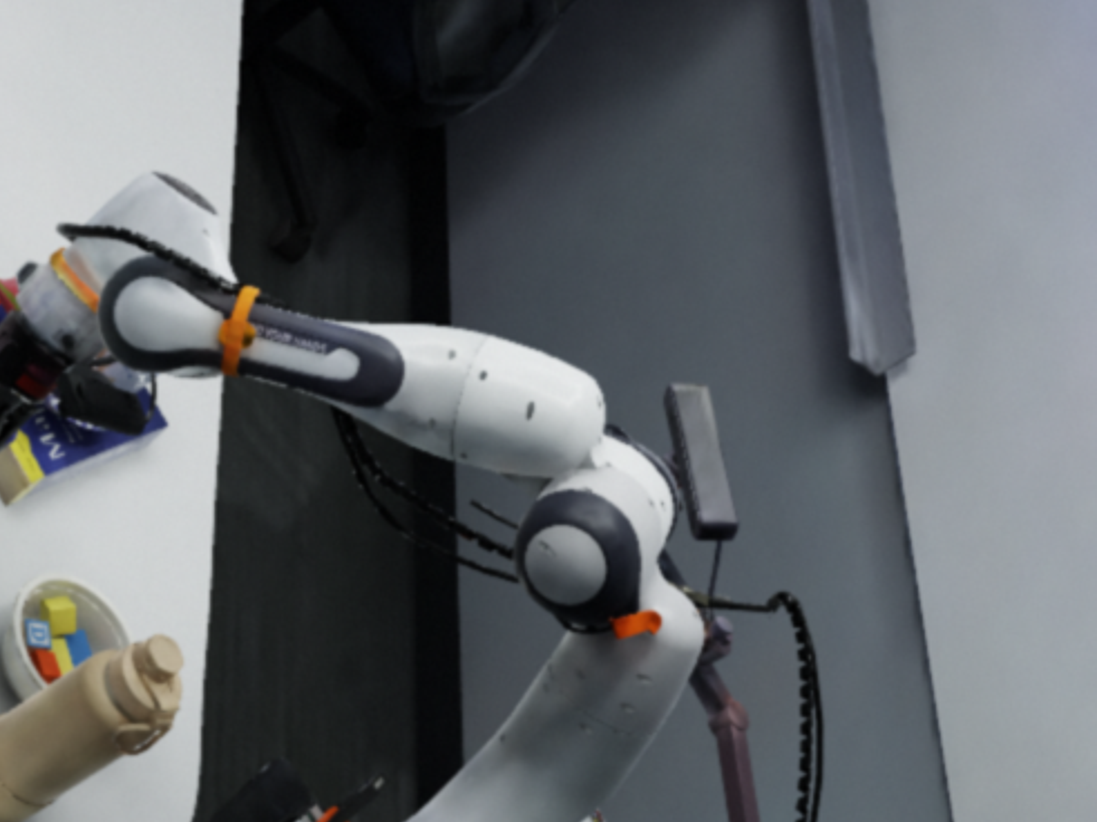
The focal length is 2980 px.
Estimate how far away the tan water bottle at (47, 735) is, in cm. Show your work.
Real size ≈ 8.9 cm
Endpoints: (25, 701), (80, 783)
Apparent size = √((80 − 25)² + (783 − 701)²) = 99 px
Depth = focal length × real size / apparent size = 2980 × 8.9 / 99 = 267.9 cm
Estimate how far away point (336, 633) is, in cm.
452.7
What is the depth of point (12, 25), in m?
3.37
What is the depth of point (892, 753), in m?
3.79
